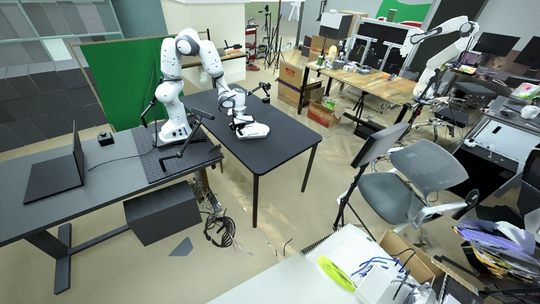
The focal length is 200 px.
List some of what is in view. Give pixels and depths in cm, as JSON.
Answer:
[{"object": "white board", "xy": [253, 128], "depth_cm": 164.3}, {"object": "laptop", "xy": [41, 175], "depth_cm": 119.0}]

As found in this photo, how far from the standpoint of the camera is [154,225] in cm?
154.1

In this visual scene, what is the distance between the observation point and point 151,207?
148.8cm

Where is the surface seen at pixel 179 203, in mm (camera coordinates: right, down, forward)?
(-683, 386, 1532)

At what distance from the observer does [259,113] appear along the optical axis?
6.199 ft

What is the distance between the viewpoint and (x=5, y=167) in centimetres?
124.7

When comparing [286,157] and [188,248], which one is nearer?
[286,157]

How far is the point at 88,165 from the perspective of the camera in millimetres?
1289

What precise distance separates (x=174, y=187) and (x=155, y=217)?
0.817ft

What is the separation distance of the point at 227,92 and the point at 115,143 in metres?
0.90

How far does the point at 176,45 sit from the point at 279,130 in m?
0.93

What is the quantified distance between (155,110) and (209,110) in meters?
0.57

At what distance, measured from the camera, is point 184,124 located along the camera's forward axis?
143.0 centimetres

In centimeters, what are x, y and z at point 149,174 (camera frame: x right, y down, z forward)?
(-73.4, 14.0, 124.3)

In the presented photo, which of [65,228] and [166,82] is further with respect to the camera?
[65,228]

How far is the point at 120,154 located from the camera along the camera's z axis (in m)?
1.38

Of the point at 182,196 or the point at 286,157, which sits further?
the point at 182,196

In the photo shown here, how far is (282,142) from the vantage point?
1.58 meters
